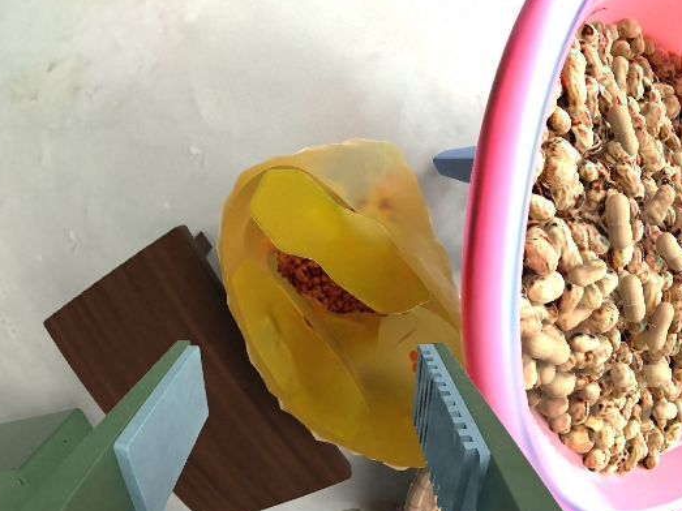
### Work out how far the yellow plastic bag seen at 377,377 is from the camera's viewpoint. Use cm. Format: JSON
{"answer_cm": 46.3}

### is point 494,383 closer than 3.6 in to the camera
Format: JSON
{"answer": false}

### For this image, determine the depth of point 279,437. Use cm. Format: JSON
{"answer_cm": 41.2}

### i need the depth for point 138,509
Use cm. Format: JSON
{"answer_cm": 6.3}

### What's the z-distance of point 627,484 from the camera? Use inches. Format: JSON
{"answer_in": 8.0}

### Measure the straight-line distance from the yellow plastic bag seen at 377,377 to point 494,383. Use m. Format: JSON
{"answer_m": 0.328}

